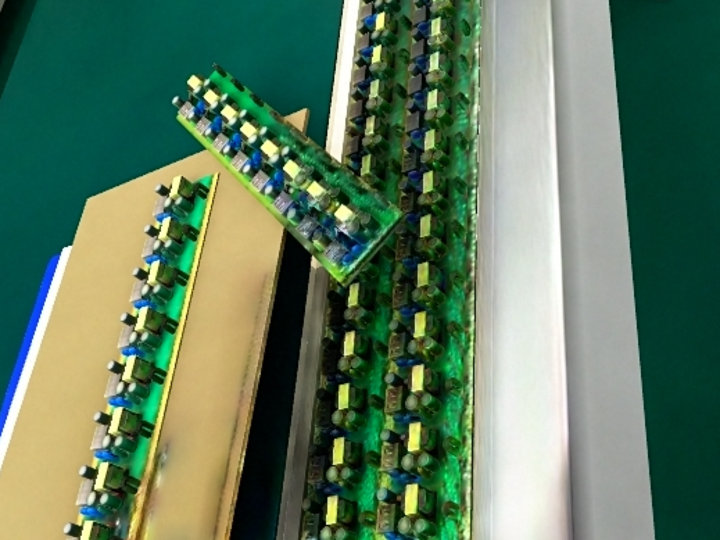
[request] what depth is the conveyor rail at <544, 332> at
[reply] About 16.9 in.
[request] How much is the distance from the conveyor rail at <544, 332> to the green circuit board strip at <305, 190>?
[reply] About 5.8 in.
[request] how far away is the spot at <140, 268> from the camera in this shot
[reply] About 21.2 in.
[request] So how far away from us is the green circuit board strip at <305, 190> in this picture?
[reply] About 19.1 in.
